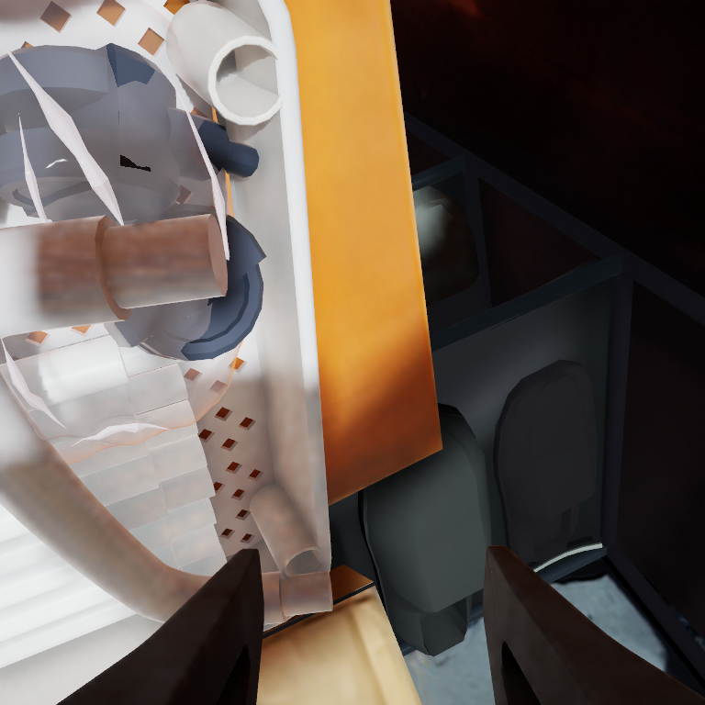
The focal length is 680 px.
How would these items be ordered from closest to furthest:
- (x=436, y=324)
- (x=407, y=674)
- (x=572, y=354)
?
(x=407, y=674)
(x=572, y=354)
(x=436, y=324)

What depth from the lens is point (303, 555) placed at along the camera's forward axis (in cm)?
31.0

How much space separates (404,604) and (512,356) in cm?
18.2

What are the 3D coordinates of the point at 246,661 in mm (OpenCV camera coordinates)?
(-16, 45, 100)

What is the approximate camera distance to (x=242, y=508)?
1.045 ft

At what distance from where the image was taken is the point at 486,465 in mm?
473

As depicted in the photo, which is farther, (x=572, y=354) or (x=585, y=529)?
(x=585, y=529)

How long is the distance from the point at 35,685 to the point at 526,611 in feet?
0.904

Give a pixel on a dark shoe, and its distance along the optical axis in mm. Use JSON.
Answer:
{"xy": [532, 424], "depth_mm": 437}

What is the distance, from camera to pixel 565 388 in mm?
432

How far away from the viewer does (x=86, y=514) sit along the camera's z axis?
0.219 meters

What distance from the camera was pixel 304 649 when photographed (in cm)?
32.1

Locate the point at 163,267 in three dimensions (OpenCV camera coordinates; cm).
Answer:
(-3.6, -1.6, 13.1)

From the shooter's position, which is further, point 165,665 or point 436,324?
point 436,324

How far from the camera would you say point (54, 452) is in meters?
0.203

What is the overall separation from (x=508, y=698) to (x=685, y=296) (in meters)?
0.310

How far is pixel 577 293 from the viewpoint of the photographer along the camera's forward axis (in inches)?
16.13

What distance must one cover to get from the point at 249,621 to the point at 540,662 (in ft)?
0.141
